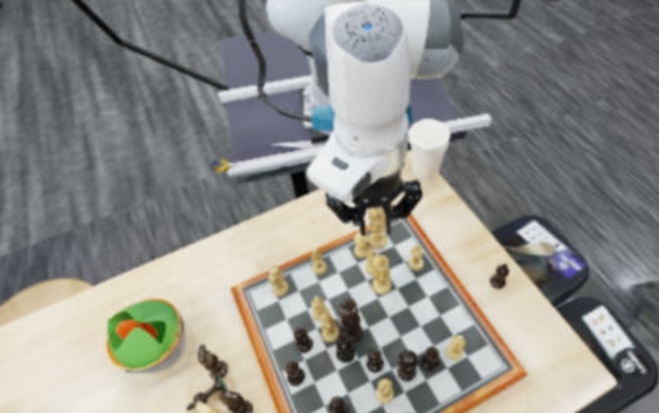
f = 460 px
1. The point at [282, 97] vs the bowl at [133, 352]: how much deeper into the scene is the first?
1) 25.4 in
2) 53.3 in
1
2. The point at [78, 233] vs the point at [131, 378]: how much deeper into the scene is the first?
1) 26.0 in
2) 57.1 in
2
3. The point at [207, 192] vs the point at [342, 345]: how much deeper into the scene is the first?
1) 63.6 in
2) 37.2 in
1
